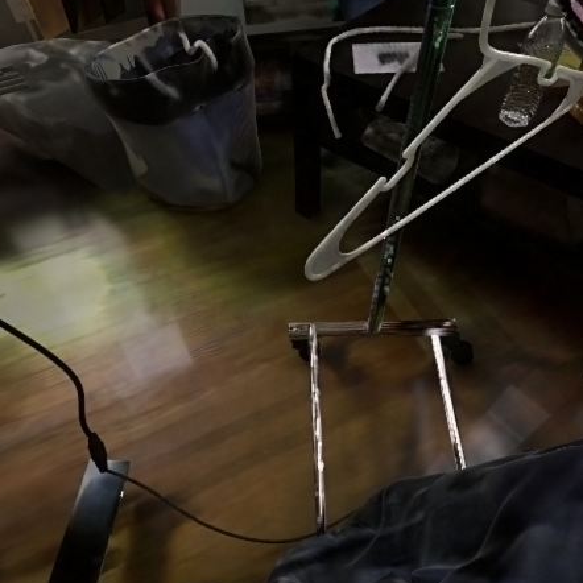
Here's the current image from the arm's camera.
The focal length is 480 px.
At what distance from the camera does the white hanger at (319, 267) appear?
43.7 cm.
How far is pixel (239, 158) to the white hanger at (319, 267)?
103.1 cm.
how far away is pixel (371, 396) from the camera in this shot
105.6 cm.
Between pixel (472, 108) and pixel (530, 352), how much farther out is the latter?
17.2 cm.
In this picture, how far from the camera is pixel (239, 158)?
139.1 cm.
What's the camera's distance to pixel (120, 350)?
114.6 cm.
